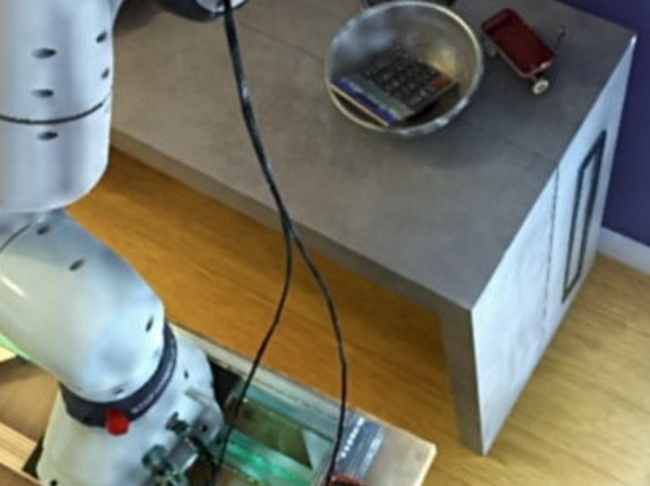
From the lens, the red toy wagon near (517, 39) is about one hundred thirty-four centimetres away.
The picture puts the spot at pixel (276, 300) at a depth of two hundred nine centimetres.
From the lens, the spot at pixel (180, 198) is about two hundred twenty-three centimetres away.
The z-distance from the camera to the spot at pixel (469, 401) is one hundred sixty-one centimetres.
The camera depth at the spot at pixel (241, 384) is one hundred seventeen centimetres.
Checking the spot at pixel (328, 413) against the spot at pixel (15, 220), the one with less depth is the spot at pixel (15, 220).
The spot at pixel (79, 239) appears at a camera distance of eighty-four centimetres.
